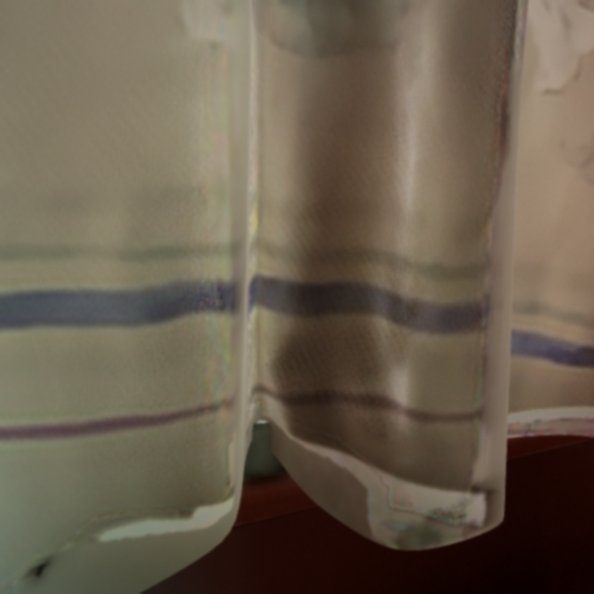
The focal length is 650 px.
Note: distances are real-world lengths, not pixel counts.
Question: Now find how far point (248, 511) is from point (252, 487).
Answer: 0.013 m

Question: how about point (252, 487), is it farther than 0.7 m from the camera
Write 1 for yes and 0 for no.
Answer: 0

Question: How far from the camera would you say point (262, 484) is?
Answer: 0.354 m

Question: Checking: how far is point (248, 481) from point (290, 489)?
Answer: 0.024 m

